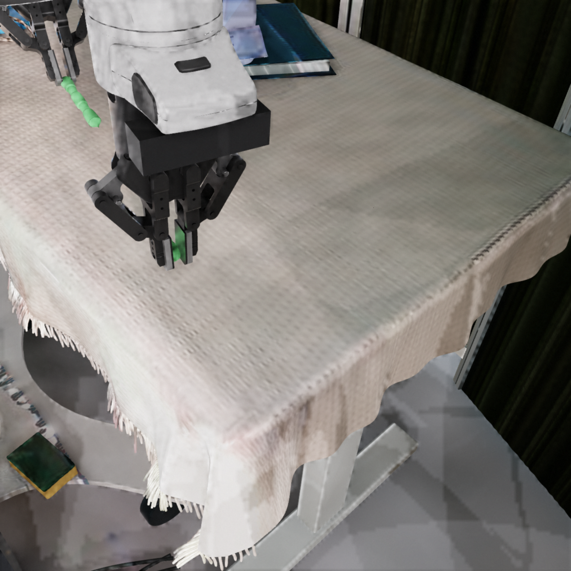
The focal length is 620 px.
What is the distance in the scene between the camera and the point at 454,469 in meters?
1.271

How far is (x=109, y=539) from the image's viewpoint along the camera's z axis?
1.133 metres

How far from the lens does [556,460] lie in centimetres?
119.4

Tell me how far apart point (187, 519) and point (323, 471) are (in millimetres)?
346

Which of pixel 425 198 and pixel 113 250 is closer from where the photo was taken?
pixel 113 250

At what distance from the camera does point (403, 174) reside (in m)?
0.698

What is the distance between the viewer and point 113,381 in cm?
57.4

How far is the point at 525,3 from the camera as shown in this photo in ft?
3.087

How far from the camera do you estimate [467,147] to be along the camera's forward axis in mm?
746

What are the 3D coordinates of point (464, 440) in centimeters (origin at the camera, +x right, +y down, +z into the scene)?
(38.4, 33.2, 132.2)

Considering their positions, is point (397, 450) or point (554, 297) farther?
point (397, 450)

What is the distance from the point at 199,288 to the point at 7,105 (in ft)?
1.332

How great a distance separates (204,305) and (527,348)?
839 mm

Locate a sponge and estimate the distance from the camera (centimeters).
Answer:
(49, 460), 102.7 centimeters

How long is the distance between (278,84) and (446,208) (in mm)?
320

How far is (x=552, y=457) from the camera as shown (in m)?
1.204

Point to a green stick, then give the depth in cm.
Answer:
(89, 117), 67.7 cm

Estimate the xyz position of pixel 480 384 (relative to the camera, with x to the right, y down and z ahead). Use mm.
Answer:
(426, 217, 1349)

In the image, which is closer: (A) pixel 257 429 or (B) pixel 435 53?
(A) pixel 257 429
